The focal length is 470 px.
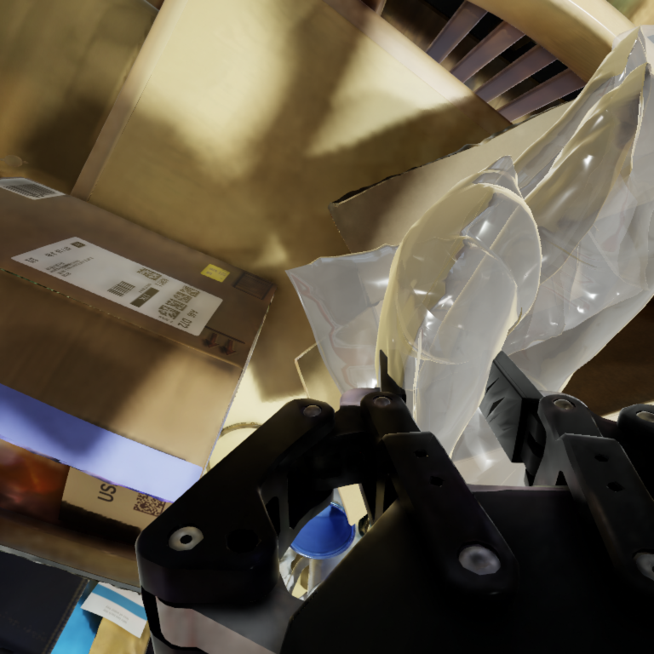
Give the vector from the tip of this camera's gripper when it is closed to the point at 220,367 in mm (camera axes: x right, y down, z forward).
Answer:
(-120, 14, 188)

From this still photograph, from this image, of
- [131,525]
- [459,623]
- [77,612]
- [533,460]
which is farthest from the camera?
[77,612]

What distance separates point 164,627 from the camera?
0.262 ft

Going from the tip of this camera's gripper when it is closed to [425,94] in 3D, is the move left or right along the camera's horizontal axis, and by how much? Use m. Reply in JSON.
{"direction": "right", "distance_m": 0.072}

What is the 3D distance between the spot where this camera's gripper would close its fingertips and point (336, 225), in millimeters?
189

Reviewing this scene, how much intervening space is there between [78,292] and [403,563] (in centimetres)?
35.3

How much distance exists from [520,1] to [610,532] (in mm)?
509

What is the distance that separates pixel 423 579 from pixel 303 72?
561 mm

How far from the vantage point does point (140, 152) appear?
560 millimetres

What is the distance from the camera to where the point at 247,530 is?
0.081 meters

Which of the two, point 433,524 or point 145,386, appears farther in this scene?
point 145,386

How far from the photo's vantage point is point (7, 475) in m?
0.429

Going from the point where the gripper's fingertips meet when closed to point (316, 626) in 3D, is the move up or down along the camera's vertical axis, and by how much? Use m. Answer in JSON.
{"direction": "down", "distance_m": 0.025}

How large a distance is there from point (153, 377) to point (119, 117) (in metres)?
0.366

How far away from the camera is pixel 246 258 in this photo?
60.0 cm

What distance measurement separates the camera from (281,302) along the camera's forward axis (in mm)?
619

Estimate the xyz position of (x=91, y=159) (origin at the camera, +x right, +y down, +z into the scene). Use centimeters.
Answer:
(-28.2, -20.1, 56.5)

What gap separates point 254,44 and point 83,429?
44.0cm

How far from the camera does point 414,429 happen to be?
11.0 centimetres

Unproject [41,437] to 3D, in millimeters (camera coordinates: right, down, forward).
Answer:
(-188, 72, 309)

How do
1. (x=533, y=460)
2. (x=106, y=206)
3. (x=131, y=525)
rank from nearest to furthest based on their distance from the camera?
(x=533, y=460) → (x=131, y=525) → (x=106, y=206)

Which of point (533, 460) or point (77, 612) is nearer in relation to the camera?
point (533, 460)

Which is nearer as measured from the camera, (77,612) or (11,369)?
(11,369)

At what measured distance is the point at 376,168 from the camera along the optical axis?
0.561 meters

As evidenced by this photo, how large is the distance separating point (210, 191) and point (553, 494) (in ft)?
1.811

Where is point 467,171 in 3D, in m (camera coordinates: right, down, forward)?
(0.097, -0.107, 0.325)

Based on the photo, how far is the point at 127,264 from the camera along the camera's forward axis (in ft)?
1.473
